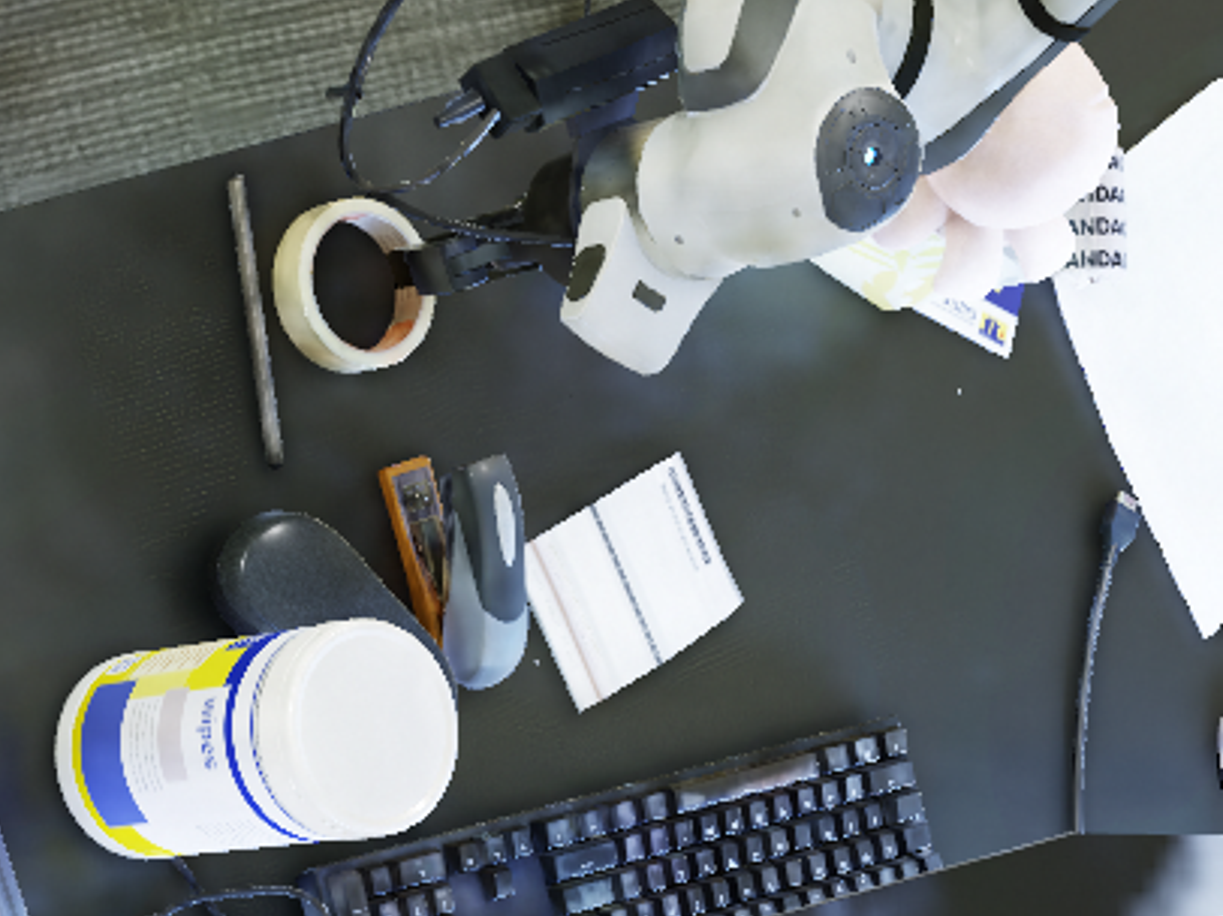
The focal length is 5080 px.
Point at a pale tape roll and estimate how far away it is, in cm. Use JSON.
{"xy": [293, 263], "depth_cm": 276.0}
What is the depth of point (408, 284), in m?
2.783
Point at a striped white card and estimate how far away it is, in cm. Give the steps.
Position in the image: (658, 531)
Edge pixels: (585, 509), (671, 653)
Span in pixels = √((671 − 585)² + (653 − 509)²) = 168 px
True span ≈ 10.0 cm
Distance = focal length × true span ÷ span in pixels = 5080 × 10.0 ÷ 168 = 302.4 cm
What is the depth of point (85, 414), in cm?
269.5
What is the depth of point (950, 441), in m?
3.066
